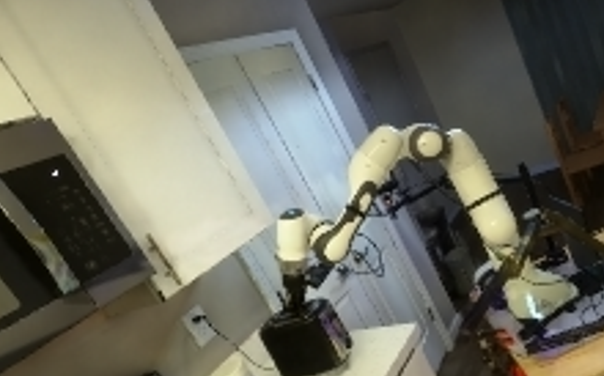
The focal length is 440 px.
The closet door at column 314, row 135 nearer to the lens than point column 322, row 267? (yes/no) no
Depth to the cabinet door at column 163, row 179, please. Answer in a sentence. The camera is 1.30 metres from the cabinet door at column 163, row 179.
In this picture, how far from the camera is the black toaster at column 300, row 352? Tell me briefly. Around 1.30 metres.
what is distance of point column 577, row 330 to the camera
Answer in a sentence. Its depth is about 1.09 metres.
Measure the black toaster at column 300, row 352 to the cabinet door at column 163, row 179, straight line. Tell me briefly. roughly 0.63 metres
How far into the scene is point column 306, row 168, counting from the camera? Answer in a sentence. The depth is 2.17 metres.
